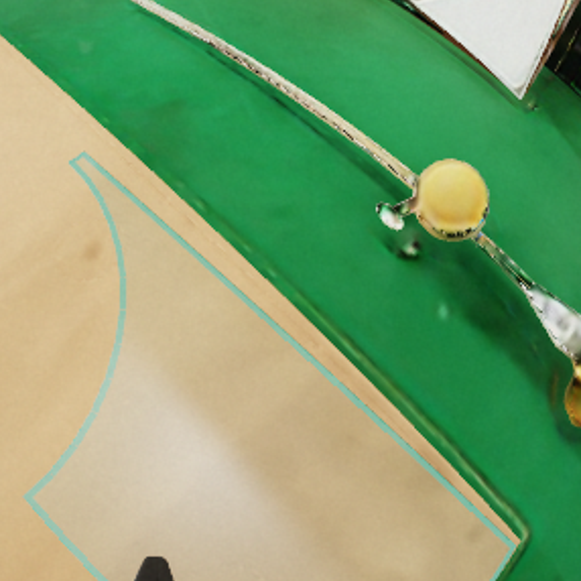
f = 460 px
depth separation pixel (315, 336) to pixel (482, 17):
88mm.
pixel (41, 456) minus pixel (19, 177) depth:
-37mm.
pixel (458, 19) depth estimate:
260mm.
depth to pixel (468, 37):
263mm.
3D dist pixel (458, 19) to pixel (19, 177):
285mm.
